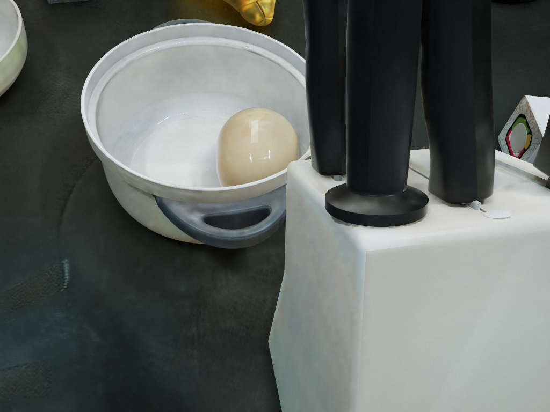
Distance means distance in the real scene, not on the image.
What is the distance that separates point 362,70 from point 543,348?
8.4cm

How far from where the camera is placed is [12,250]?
250 millimetres

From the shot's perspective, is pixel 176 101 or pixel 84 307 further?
pixel 176 101

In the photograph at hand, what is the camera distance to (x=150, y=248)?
258 mm

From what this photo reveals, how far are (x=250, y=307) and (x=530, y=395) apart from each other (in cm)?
13.5

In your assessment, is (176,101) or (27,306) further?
(176,101)

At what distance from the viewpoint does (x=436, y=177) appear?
124 mm

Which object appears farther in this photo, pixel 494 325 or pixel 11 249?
pixel 11 249

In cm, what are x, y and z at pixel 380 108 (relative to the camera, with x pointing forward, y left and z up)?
(10.7, -2.2, 2.0)

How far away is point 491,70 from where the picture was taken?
0.114 meters

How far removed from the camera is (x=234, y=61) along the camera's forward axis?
0.957ft

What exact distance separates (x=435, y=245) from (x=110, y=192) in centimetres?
20.6

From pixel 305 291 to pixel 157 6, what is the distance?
0.302 meters

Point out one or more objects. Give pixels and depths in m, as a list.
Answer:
- toy sharpening steel (381,83): 0.105 m
- toy kitchen knife (443,80): 0.113 m

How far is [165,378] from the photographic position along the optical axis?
0.220m

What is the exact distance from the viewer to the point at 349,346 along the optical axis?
120 mm

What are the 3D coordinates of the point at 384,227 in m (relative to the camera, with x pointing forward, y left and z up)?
(0.112, -0.024, -0.005)

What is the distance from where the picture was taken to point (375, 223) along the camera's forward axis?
0.111 meters
